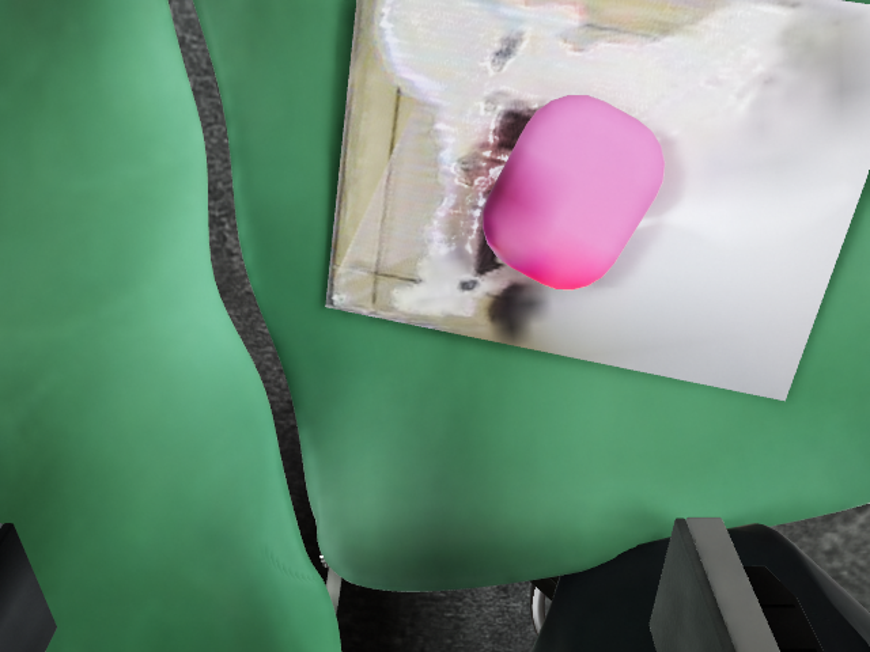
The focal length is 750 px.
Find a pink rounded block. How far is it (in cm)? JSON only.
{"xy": [553, 222], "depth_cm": 40.2}
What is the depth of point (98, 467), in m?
0.329
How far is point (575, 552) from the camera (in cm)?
49.3
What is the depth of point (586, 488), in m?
0.498
